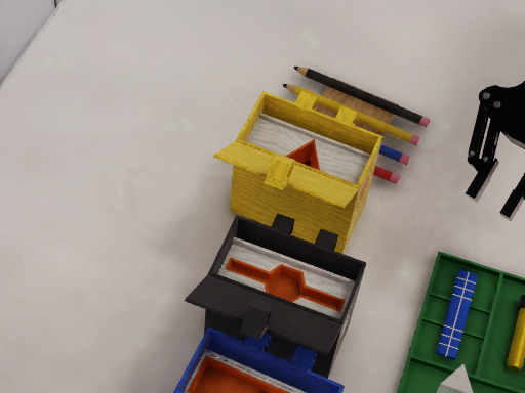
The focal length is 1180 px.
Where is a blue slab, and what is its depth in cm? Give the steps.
Location: (454, 318)
Edges: (447, 311), (466, 317)
Size in pixels = sqrt((466 - 447)**2 + (317 - 311)**2) = 20 px
Real size ~ 1.6 cm
Distance = focal length * real size / size in pixels = 1180 * 1.6 / 20 = 94.4 cm
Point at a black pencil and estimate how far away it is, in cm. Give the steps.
Location: (333, 84)
Edges: (294, 67), (428, 123)
Size in pixels = sqrt((428 - 294)**2 + (123 - 67)**2) = 145 px
Real size ~ 12.9 cm
Distance = focal length * real size / size in pixels = 1180 * 12.9 / 145 = 105.0 cm
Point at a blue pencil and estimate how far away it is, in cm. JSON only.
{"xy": [387, 153], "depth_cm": 100.5}
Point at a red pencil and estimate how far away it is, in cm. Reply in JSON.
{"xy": [382, 173], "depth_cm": 99.2}
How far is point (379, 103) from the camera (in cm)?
103.4
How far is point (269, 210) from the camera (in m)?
0.955
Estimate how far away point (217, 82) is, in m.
1.055
